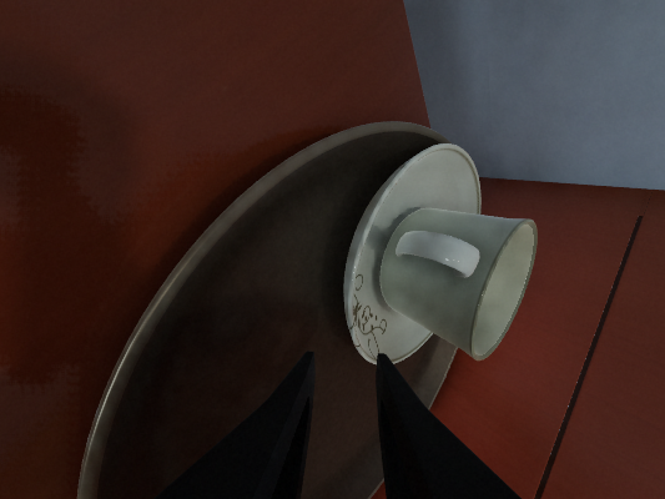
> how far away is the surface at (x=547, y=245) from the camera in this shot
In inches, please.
The camera is 12.0 in from the surface at (x=547, y=245).
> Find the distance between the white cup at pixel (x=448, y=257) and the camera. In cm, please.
I'd estimate 9.3 cm.
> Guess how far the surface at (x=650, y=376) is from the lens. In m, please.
Close to 0.204 m.
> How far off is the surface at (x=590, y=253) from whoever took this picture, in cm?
27.7 cm or so.
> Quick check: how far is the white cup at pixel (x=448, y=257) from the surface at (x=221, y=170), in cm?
Estimated: 8.6 cm.
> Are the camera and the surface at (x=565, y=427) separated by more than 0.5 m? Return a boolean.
False
